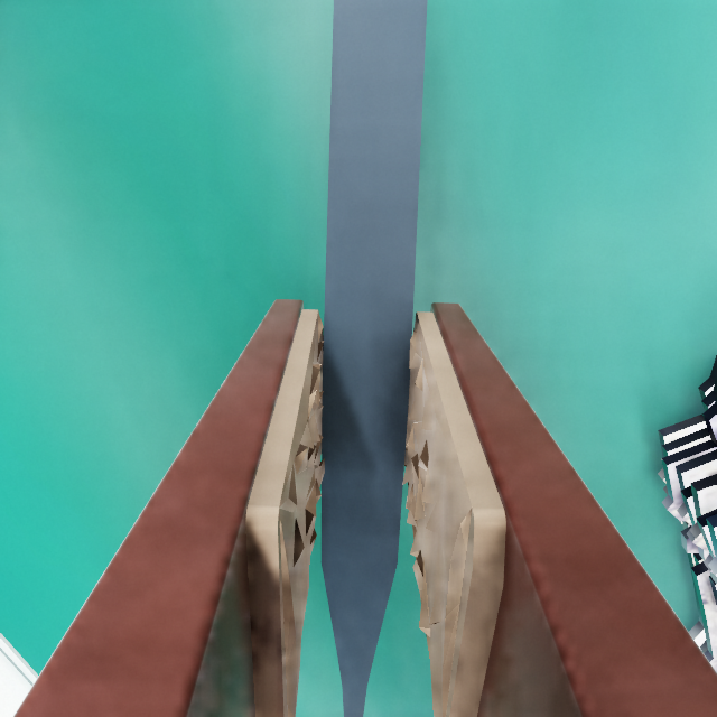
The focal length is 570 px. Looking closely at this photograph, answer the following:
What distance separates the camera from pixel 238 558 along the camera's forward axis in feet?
0.106

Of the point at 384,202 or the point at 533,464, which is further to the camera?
the point at 384,202

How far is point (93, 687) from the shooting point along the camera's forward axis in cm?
2.3

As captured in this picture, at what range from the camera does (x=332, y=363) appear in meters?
0.068

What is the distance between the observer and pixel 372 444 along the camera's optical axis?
0.072 metres

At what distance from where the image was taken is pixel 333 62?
0.055 meters

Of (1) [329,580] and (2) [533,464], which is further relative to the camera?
(1) [329,580]

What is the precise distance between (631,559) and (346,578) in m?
0.056

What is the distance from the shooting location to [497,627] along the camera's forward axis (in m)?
0.036

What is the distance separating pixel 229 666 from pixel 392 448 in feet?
0.142

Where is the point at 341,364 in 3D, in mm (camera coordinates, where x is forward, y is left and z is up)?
(68, 2, -1)

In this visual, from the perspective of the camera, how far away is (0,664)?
0.155m

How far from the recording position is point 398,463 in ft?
0.239

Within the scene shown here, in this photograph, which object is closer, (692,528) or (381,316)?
(381,316)

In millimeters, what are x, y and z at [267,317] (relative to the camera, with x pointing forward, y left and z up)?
(64, 10, 5)

